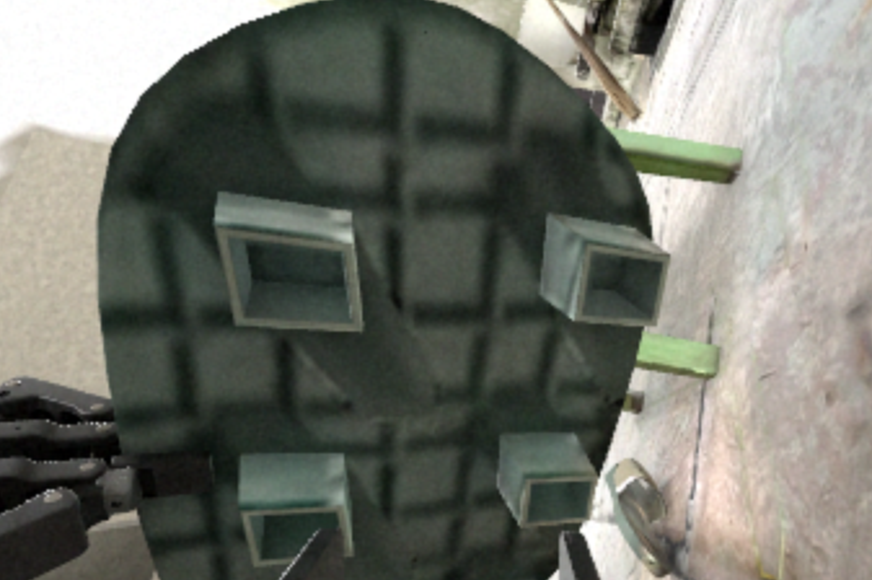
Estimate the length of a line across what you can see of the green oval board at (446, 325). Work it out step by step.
Actual size ≈ 24.5 cm
Edges: (114, 409), (667, 271)
Apparent size = √((667 − 114)² + (409 − 271)²) = 570 px
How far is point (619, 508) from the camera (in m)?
0.701
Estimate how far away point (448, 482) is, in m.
0.294
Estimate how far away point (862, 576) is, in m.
0.329
